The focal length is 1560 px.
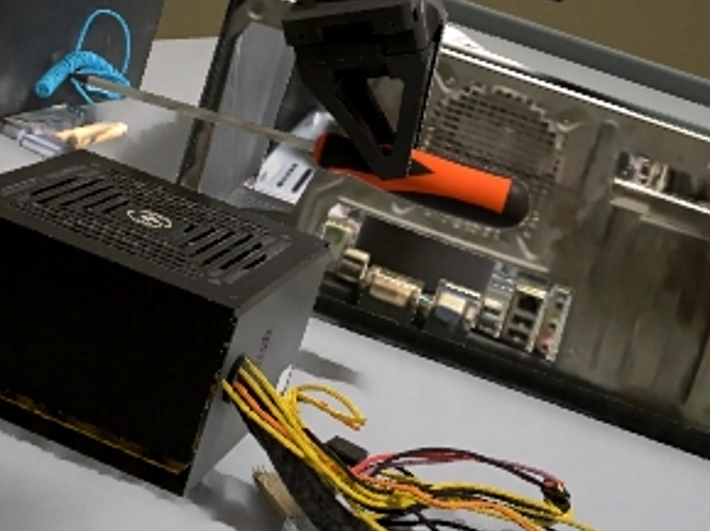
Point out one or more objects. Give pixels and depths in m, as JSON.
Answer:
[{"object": "black computer component", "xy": [126, 258], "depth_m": 0.657}]

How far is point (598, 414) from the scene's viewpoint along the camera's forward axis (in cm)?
92.9

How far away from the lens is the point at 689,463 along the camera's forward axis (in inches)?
35.93

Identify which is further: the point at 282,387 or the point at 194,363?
the point at 282,387

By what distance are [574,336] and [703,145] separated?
0.134 m

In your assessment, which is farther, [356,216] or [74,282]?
[356,216]

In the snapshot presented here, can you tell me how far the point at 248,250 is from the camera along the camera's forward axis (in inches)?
29.79

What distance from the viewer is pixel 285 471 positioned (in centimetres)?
65.0

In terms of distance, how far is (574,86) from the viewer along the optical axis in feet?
3.634

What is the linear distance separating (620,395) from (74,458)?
0.378 metres

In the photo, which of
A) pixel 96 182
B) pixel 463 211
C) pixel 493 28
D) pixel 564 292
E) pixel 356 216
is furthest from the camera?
pixel 493 28

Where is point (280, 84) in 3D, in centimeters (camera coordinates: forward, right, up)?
(117.7, -5.6, 13.7)

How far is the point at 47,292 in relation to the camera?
25.92 inches

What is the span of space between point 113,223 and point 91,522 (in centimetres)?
14.3

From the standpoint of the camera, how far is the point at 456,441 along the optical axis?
82.8cm

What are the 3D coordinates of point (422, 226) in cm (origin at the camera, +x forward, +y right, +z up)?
(92.1, 3.9, 2.3)

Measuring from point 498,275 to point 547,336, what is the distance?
6.88 inches

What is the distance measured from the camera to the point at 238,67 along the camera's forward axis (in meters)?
0.986
